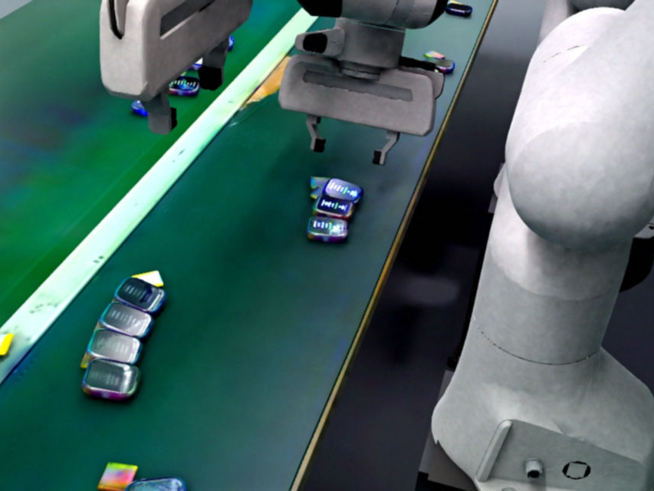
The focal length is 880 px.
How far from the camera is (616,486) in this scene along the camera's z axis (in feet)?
2.496

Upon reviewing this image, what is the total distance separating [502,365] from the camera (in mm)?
726

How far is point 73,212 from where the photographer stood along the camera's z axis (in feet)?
3.560

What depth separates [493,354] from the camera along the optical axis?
28.71 inches

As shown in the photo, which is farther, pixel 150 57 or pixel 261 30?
pixel 261 30

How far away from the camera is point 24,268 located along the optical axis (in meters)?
0.989

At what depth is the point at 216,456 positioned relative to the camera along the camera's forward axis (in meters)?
0.789

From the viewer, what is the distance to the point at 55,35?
4.986ft

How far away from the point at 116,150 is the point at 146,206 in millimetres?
156

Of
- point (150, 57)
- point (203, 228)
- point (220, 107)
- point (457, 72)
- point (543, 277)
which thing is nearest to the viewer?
point (150, 57)

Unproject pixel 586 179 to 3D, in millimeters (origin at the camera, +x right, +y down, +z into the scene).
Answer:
(156, -40, 533)

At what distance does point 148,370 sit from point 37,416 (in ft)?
0.369

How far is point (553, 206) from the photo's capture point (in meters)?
0.550

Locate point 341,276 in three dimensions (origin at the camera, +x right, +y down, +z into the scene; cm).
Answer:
(1.7, 3.6, 101.9)

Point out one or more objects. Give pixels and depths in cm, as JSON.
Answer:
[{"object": "side rail", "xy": [59, 291], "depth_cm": 95.4}, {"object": "smartwatch", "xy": [335, 191], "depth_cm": 114.0}]

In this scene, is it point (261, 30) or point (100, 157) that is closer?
point (100, 157)

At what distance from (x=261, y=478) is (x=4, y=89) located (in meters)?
0.838

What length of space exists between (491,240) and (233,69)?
85.6 cm
